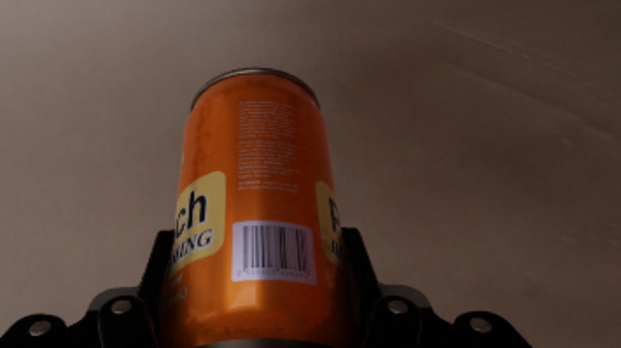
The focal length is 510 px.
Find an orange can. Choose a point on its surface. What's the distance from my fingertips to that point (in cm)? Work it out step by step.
Where the fingertips would meet: pixel (258, 246), depth ~ 17.9 cm
Orange can: pixel (293, 306), depth ~ 13.0 cm
Ahead = object depth - fingertip depth = 13.0 - 17.9 = -4.9 cm
Right of the fingertips ~ 0.8 cm
Down from the fingertips ~ 0.2 cm
Distance = sqrt(ahead**2 + right**2 + down**2) = sqrt((-4.9)**2 + 0.8**2 + 0.2**2) = 5.0 cm
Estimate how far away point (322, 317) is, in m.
0.132
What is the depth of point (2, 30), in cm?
31.9
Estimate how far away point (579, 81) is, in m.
0.308
